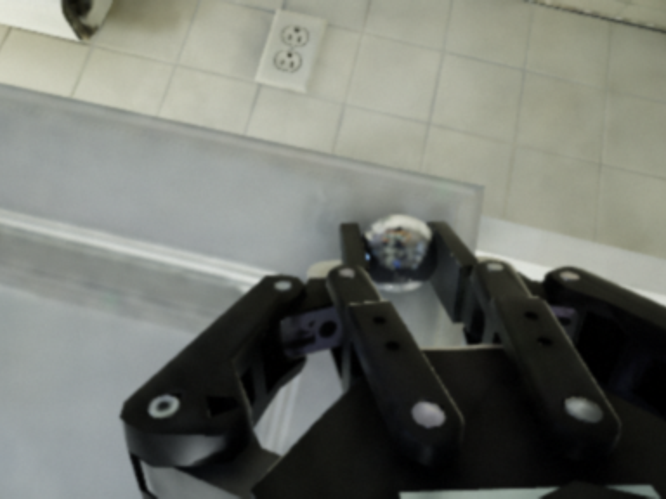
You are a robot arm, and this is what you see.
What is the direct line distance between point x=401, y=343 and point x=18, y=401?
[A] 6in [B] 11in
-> [A] 6in
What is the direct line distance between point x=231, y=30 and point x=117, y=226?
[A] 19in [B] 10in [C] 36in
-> [A] 19in
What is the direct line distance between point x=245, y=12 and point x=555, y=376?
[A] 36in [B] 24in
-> [B] 24in
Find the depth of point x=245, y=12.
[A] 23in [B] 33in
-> [A] 23in
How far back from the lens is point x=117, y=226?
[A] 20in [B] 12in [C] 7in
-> [C] 7in
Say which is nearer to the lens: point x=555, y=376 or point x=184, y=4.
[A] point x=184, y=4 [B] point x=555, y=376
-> [B] point x=555, y=376
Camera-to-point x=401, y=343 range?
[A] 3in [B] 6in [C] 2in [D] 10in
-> [A] 3in
